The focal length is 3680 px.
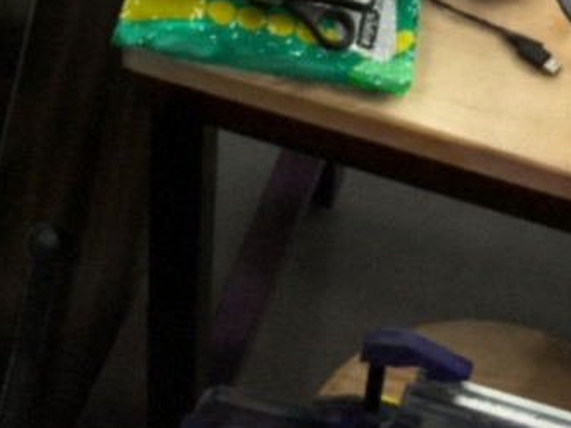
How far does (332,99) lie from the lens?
10.168ft

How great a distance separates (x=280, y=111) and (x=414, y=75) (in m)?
0.119

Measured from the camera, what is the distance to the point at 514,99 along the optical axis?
122.28 inches

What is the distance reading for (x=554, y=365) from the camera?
333.4 centimetres

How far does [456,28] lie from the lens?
10.314ft

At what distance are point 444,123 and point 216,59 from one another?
19.9 cm

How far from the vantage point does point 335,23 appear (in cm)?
310.4

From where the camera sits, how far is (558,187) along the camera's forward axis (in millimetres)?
3088

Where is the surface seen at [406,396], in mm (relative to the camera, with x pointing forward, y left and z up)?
(2996, -98, -148)

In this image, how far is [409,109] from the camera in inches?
121.89

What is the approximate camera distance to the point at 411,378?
10.898 feet

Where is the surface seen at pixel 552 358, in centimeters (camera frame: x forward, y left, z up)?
(333.8, -24.3, -13.1)
